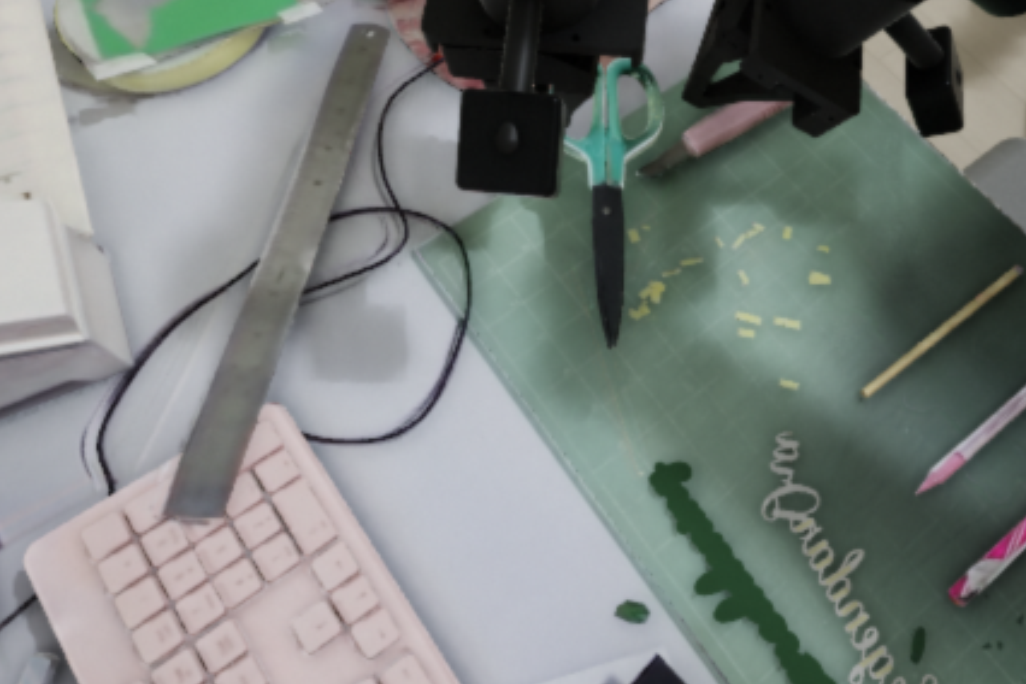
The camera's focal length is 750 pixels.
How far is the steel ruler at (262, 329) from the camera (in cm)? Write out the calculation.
Actual span ≈ 32.5 cm
Edges: (189, 517), (382, 24)
Apparent span = √((382 − 189)² + (517 − 24)²) = 529 px
Depth = focal length × actual span / apparent span = 750 × 32.5 / 529 = 46.1 cm
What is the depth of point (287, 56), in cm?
50.0
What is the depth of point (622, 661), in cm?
36.4
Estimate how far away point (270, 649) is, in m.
0.35
